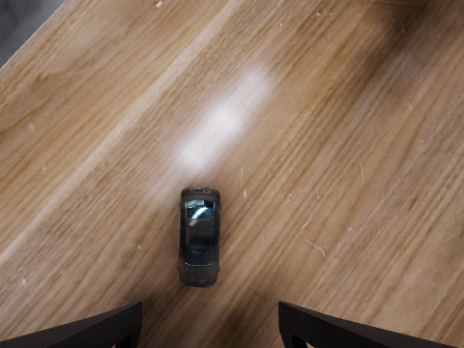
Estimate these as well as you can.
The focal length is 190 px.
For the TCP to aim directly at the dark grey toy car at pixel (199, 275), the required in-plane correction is 0.6cm to the left and 0.2cm up.
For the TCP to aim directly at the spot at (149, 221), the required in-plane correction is 4.7cm to the left and 3.6cm up.
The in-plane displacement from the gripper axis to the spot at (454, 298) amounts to 19.2cm to the right and 2.2cm down.
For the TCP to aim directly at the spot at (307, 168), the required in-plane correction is 8.1cm to the right and 7.9cm up.
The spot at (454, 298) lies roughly 20.1cm from the fingertips.
